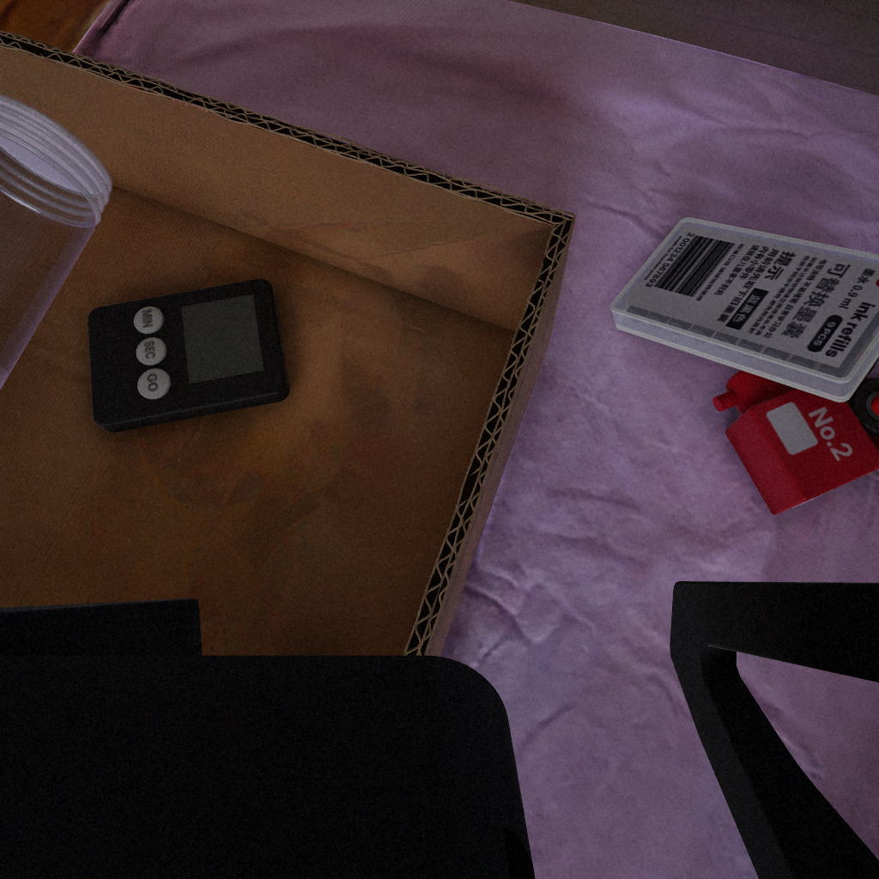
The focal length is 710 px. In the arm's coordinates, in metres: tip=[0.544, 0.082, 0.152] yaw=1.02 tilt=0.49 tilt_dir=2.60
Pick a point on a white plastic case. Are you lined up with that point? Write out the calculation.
White plastic case: at (798, 318)
Going straight down, the gripper lands at: (438, 638)
Gap right in the picture ≈ 0.114 m
Gap up in the picture ≈ 0.099 m
Picture right, in the arm's axes = (cos(yaw), sin(yaw)) = (cos(1.02), sin(1.02)) = (0.523, 0.852)
Picture up, in the arm's axes = (-sin(yaw), cos(yaw)) = (-0.852, 0.523)
Move = gap right · picture right + gap up · picture up = 0.114 · (0.523, 0.852) + 0.099 · (-0.852, 0.523) = (-0.025, 0.149) m
Target = tip + move = (0.544, 0.082) + (-0.025, 0.149) = (0.519, 0.231) m
Distance to move = √((-0.025)² + 0.149²) = 0.151 m
Lined up (within 0.02 m)? 0.151 ≥ 0.02, so no
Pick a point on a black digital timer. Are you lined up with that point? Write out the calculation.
Black digital timer: at (197, 333)
Going straight down, the gripper lands at: (438, 638)
Gap right in the picture ≈ -0.086 m
Gap up in the picture ≈ 0.103 m
Picture right, in the arm's axes = (cos(yaw), sin(yaw)) = (cos(1.02), sin(1.02)) = (0.523, 0.852)
Picture up, in the arm's axes = (-sin(yaw), cos(yaw)) = (-0.852, 0.523)
Move = gap right · picture right + gap up · picture up = -0.086 · (0.523, 0.852) + 0.103 · (-0.852, 0.523) = (-0.133, -0.019) m
Target = tip + move = (0.544, 0.082) + (-0.133, -0.019) = (0.411, 0.063) m
Distance to move = √((-0.133)² + (-0.019)²) = 0.134 m
Lined up (within 0.02 m)? 0.134 ≥ 0.02, so no
